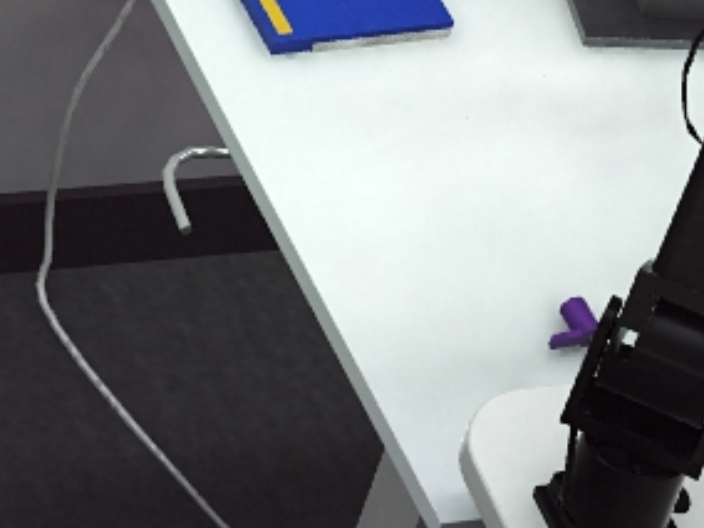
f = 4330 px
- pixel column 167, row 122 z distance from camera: 3.42 m
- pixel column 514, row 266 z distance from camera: 2.60 m
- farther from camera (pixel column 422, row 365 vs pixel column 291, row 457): pixel column 291, row 457
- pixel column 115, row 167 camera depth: 3.44 m
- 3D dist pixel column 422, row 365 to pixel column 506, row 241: 0.13 m
